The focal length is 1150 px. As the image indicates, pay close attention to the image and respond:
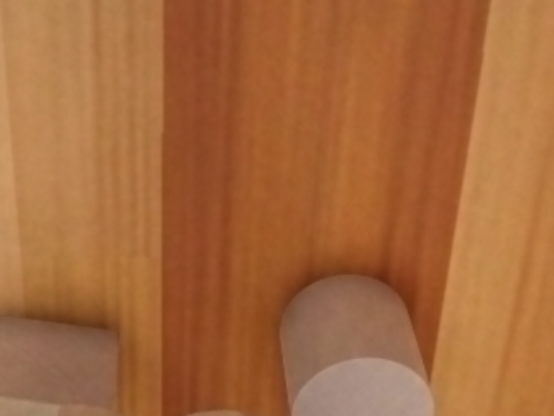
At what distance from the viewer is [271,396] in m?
0.260

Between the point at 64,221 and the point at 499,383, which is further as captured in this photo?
the point at 499,383

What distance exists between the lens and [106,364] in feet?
0.774

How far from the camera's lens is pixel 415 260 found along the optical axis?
9.64 inches

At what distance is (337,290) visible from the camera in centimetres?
24.0

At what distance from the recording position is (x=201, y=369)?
0.255 metres

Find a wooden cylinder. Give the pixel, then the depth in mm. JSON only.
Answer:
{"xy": [367, 339], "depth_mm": 224}

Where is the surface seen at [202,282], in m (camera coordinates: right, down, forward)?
(-0.016, 0.016, 0.244)

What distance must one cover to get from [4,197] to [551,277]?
0.380 feet

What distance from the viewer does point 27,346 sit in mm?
235

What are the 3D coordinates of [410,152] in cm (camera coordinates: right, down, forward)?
(2.6, -1.1, 23.2)

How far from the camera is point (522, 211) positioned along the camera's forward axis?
24.1 centimetres

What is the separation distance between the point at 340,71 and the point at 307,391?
61 mm

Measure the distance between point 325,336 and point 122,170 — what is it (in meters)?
0.052

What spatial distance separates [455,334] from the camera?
0.836 ft

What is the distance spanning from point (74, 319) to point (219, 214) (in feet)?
0.132
